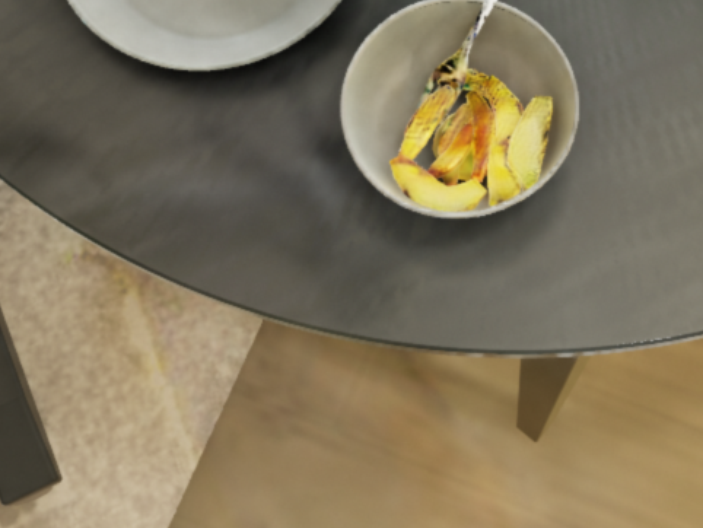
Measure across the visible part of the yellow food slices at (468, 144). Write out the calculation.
True size ≈ 8.5 cm
Edge pixels: (408, 121), (540, 171)
Size in pixels = √((540 − 408)² + (171 − 121)²) = 141 px
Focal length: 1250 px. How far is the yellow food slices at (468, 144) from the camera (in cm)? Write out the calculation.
Depth = focal length × true size ÷ size in pixels = 1250 × 8.5 ÷ 141 = 75.4 cm
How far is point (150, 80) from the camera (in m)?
0.794
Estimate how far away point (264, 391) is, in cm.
147.3
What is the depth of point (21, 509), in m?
1.417
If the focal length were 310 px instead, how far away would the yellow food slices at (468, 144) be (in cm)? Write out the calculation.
Depth = focal length × true size ÷ size in pixels = 310 × 8.5 ÷ 141 = 18.7 cm
